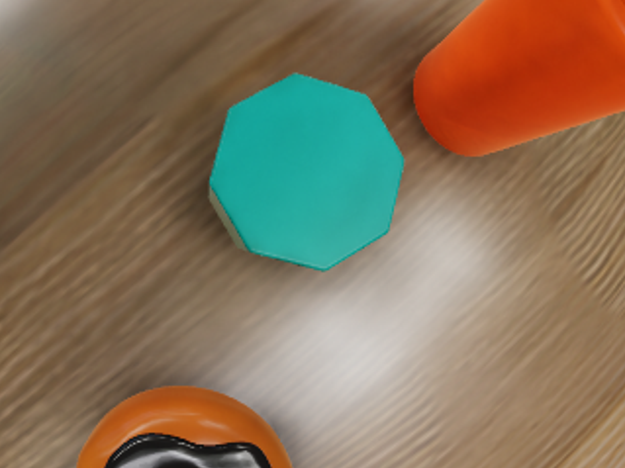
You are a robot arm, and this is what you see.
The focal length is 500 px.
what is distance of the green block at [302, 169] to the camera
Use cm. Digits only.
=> 9.8
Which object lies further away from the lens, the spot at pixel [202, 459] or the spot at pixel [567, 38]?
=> spot at pixel [202, 459]
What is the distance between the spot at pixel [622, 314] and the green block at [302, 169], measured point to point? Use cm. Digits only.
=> 14.3
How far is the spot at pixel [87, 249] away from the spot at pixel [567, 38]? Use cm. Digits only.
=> 12.3
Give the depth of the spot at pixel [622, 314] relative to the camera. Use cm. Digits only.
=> 16.5
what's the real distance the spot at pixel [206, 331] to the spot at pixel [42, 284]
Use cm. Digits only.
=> 4.8
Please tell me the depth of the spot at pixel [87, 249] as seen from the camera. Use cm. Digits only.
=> 12.7
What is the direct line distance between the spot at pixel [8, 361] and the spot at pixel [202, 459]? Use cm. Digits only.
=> 6.5
